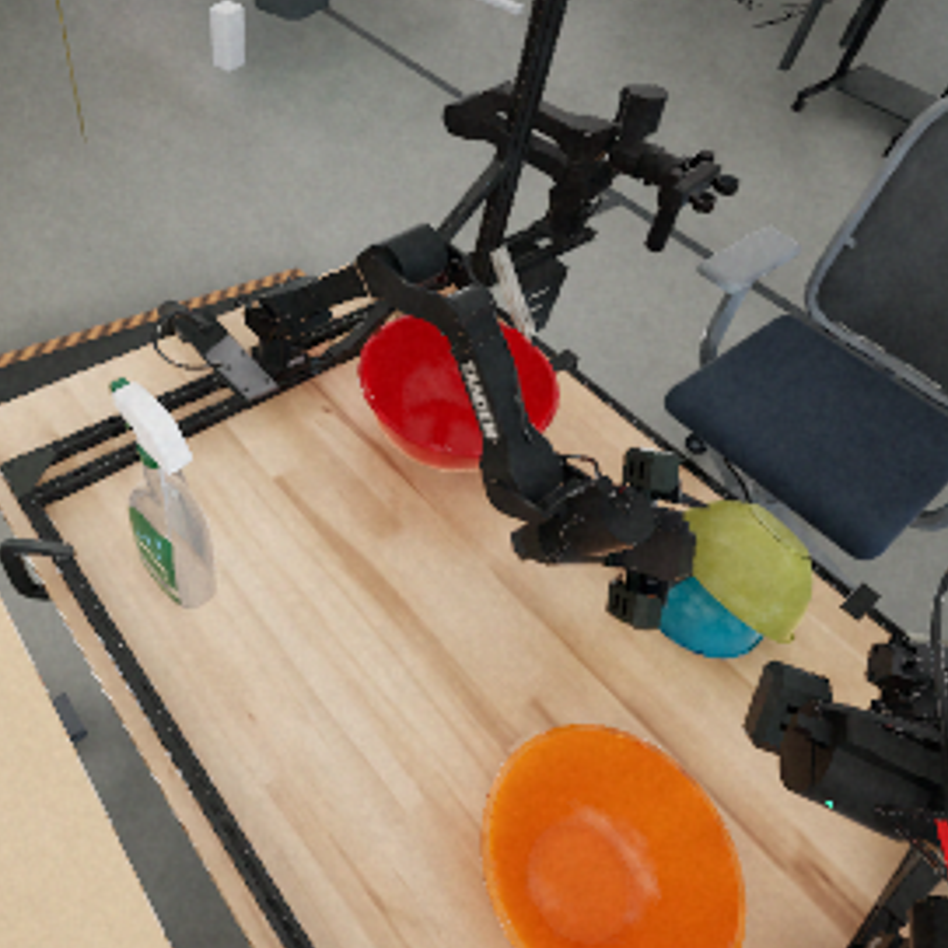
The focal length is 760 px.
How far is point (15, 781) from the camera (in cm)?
67.6
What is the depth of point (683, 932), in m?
0.653
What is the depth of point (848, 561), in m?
2.056
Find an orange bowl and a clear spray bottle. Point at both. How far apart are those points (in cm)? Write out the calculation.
Orange bowl: pixel (599, 890), depth ≈ 70.1 cm
Clear spray bottle: pixel (180, 543), depth ≈ 73.9 cm
Difference in the image plane ≈ 50.3 cm
Depth difference = 73.9 - 70.1 = 3.8 cm
Distance = √(difference in the image plane² + depth difference²) = √(50.3² + 3.8²) = 50.4 cm
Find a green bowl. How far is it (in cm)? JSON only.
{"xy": [732, 543], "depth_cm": 81.4}
